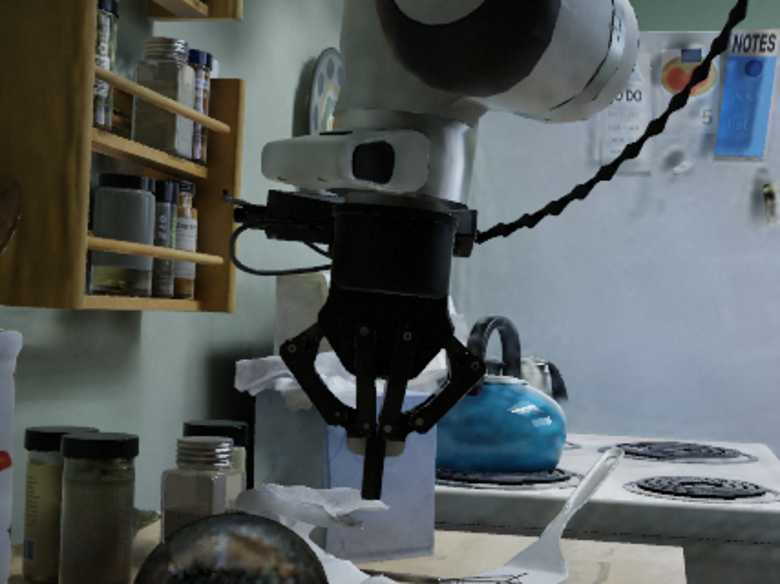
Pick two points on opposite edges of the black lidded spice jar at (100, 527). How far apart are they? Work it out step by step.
True span ≈ 4.7 cm
Edge pixels: (60, 526), (133, 529)
Apparent span = √((133 - 60)² + (529 - 526)²) = 73 px
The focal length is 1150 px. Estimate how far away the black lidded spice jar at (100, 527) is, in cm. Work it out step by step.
Distance = focal length × true span / apparent span = 1150 × 4.7 / 73 = 74.0 cm
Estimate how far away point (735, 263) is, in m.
2.036
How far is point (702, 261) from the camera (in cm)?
204.5
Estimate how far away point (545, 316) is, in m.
2.093
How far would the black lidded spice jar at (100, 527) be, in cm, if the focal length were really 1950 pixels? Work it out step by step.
Distance = focal length × true span / apparent span = 1950 × 4.7 / 73 = 125.5 cm
